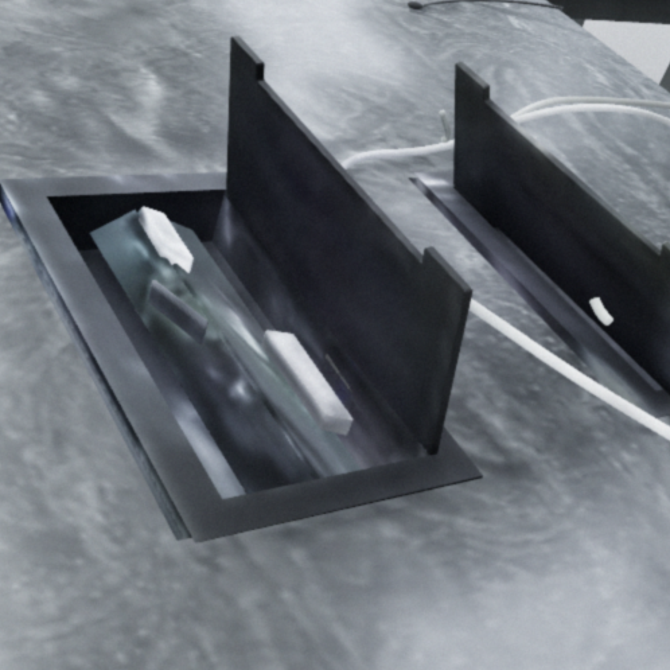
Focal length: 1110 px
If you stretched a string from the surface at (335, 116) straight to the black outlet flap lid located at (306, 222), how long would it be? In inches, please. Format: JSON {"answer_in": 8.2}
How far apart, point to point, are the surface at (320, 7) and the surface at (521, 587)? In inches, please. Format: JSON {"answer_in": 21.3}
How far do you reckon the surface at (358, 663) is from the surface at (172, 647)? In inches, please. Format: JSON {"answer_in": 2.4}
How do the black outlet flap lid located at (306, 222) and the surface at (521, 587) compare, which is closer to the camera? Format: JSON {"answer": "surface at (521, 587)"}
please estimate depth for the surface at (358, 663)
In inches, please. Format: JSON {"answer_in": 14.2}
When you look at this picture and think about how far things are from the camera, which would you say is nearer, the surface at (335, 116) or the surface at (619, 232)? Format: JSON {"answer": "surface at (619, 232)"}
is the surface at (485, 392) behind the surface at (172, 647) depth-wise
Format: JSON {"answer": true}
